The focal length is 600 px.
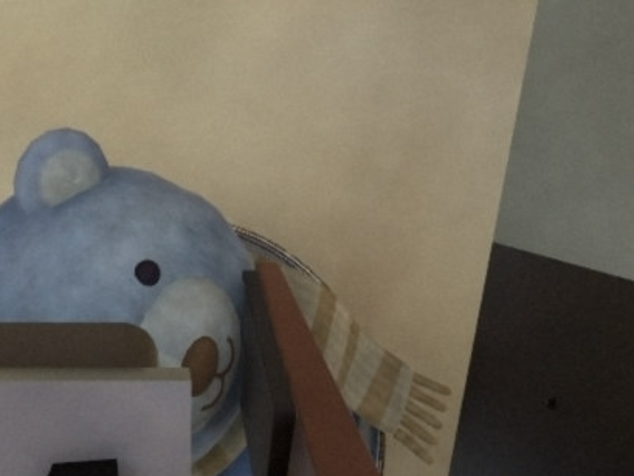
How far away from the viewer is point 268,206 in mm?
235

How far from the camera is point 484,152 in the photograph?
261mm

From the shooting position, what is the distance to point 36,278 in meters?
0.091

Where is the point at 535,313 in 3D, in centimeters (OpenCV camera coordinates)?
(19.8, 7.0, 67.5)

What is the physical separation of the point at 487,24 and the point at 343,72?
0.064 m

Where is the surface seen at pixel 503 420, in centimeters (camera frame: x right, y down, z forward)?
(16.1, 16.8, 65.3)

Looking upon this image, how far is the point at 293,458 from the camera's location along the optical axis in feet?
0.298

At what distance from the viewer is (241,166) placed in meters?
0.234

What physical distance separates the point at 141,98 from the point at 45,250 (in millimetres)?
148

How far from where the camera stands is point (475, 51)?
265 millimetres

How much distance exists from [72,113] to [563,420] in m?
0.589

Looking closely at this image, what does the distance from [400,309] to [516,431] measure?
46.2 centimetres

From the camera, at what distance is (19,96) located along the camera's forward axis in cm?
21.4

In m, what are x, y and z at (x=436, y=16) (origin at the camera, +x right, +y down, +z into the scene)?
(0.046, -0.092, 0.263)

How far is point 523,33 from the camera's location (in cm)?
27.2

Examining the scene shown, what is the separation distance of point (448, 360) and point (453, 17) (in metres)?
0.137

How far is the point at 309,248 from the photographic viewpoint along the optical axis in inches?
9.35

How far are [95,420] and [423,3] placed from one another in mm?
261
